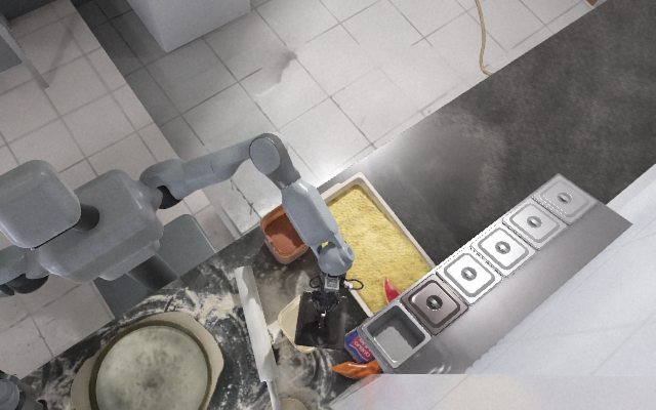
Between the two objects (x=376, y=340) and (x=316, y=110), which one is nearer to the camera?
(x=376, y=340)

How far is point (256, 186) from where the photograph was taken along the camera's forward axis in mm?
2957

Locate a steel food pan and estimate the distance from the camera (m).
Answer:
(410,335), 1.594 m

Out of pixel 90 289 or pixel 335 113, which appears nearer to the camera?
pixel 90 289

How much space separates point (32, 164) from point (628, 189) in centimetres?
228.9

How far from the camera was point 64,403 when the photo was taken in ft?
5.344

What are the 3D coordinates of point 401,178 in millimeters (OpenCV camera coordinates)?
(315, -112, 2047)

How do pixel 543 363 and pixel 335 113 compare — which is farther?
pixel 335 113

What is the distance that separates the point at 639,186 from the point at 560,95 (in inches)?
21.40

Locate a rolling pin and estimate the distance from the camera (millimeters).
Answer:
(248, 289), 1755 millimeters

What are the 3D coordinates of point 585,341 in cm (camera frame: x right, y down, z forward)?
(55.0, 29.2, 101.6)

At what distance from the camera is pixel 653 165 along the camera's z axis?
86.88 inches

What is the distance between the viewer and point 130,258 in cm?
151.3

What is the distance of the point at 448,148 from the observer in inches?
83.53

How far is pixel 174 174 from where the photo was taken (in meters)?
1.330

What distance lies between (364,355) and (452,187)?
81.0cm

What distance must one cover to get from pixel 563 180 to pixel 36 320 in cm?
258.3

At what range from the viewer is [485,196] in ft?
6.765

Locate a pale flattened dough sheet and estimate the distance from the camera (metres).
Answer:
(214, 356), 1.725 metres

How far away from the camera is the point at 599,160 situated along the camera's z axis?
2.185 m
